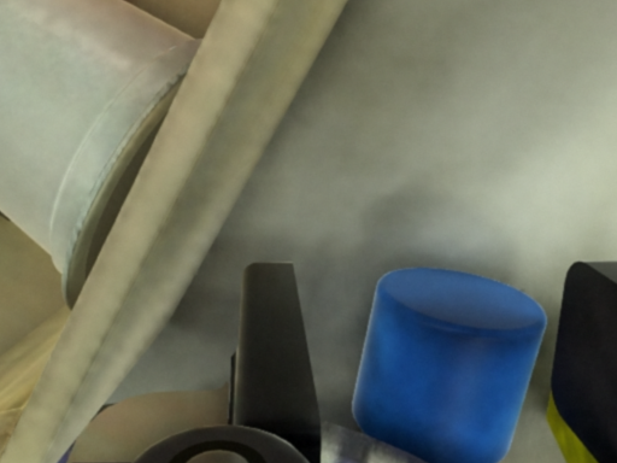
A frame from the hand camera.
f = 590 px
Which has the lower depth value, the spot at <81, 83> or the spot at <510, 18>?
spot at <81, 83>
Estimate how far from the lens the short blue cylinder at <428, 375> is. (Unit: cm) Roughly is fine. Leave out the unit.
10
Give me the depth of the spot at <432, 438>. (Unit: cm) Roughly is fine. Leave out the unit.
10
